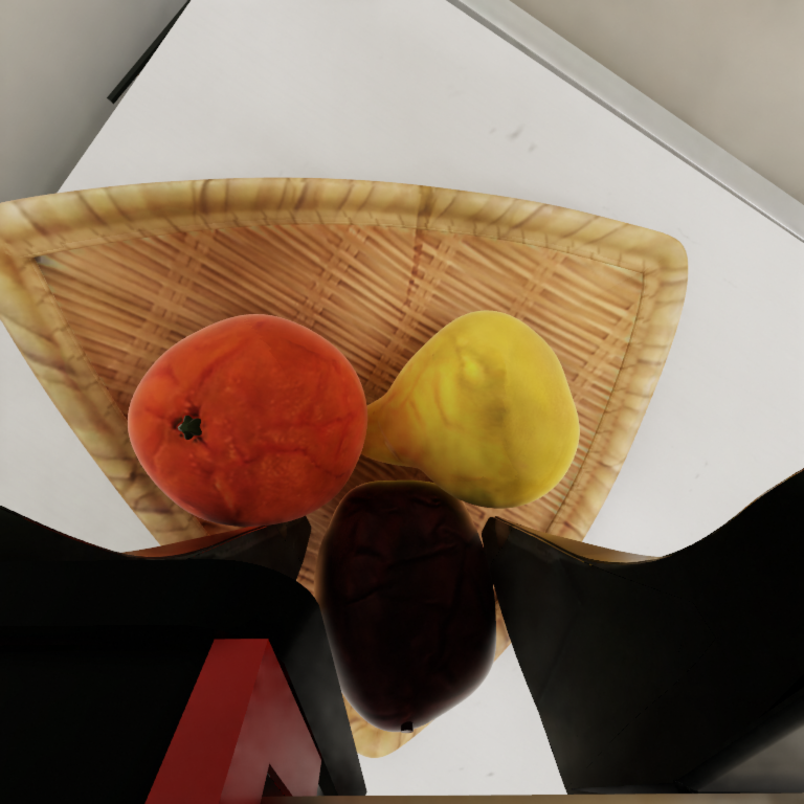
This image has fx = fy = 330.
> Please tell me how far I should go up or down in the gripper's frame to center on the surface at [474, 220]. Measure in centimetres. Return JSON. Count up as positive.
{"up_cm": 9.8}
> Which way should you move, and how far in each direction, so you point directly at the surface at [509, 82] (centimetres)? Return JSON. Use signs: + is left and up.
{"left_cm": -5.9, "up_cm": 15.7}
> what's the in-plane offset to the surface at [86, 57] from the tool tip's line
Measure in centimetres. Return JSON. Count left and up as positive.
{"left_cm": 18.7, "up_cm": 17.8}
